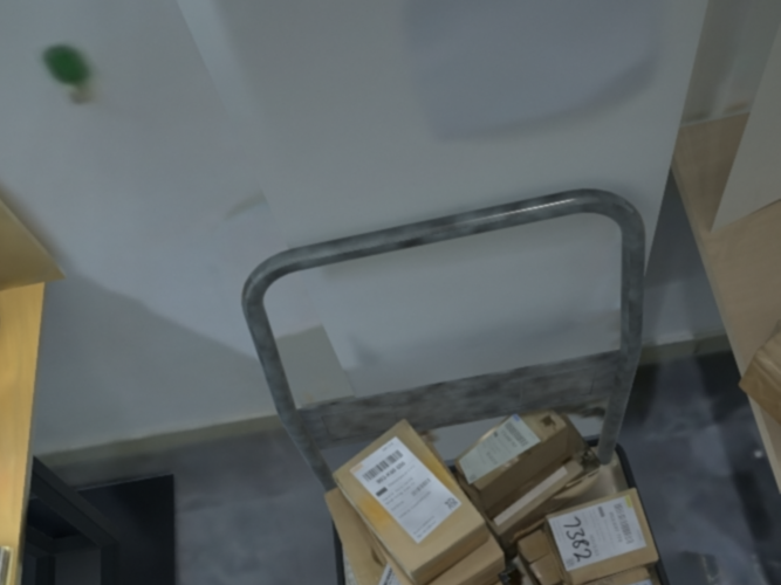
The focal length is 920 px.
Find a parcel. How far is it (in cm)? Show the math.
Pixel: (431, 503)
Opposite edges: (366, 447), (456, 561)
Size in the image = √((456 - 366)² + (561 - 447)²) = 145 px
True size ≈ 18.3 cm
Distance from the camera = focal length · true size / size in the image = 920 · 18.3 / 145 = 116.1 cm
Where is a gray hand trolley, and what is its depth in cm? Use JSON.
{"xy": [322, 422], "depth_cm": 130.8}
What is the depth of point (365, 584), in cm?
130.5
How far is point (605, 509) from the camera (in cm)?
134.4
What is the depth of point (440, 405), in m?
1.298
